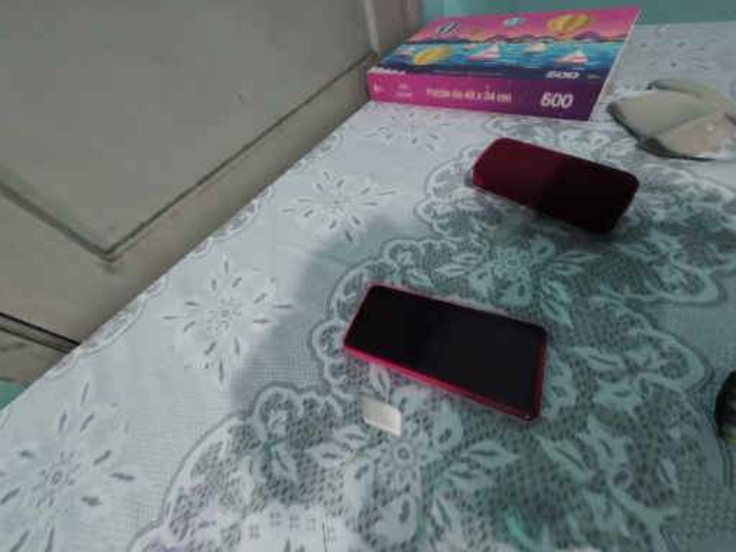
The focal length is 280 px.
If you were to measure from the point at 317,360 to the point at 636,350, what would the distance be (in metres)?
0.274

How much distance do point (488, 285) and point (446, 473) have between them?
17.2 cm

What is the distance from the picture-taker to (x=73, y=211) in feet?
1.086

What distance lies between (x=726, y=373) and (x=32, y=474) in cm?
60.4

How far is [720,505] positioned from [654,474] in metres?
0.031

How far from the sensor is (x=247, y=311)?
0.337 m

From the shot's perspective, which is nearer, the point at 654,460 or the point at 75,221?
the point at 654,460

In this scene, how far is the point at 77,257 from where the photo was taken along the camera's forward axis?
343 mm

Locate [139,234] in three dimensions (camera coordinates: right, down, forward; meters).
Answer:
(-0.314, -0.056, 0.389)

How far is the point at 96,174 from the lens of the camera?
1.098ft

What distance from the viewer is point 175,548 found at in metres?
0.216

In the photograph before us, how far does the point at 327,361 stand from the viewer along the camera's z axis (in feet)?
0.915

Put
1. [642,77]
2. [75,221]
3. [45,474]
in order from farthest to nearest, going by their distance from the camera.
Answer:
[642,77], [75,221], [45,474]

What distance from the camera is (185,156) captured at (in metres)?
0.401

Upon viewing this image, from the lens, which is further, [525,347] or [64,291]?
[64,291]

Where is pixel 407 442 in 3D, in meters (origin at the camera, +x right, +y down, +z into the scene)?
(0.031, 0.133, 0.225)

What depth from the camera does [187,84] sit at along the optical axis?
1.220 feet

